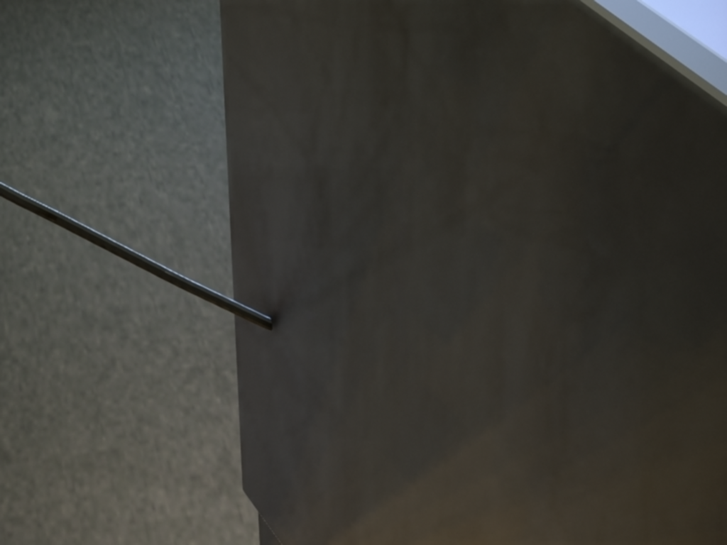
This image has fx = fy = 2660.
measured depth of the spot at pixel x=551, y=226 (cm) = 72.5
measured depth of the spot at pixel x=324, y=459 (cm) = 95.1
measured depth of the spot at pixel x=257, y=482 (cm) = 103.5
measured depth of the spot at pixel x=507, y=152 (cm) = 74.4
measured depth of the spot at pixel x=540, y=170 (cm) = 72.4
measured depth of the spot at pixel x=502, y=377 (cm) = 77.9
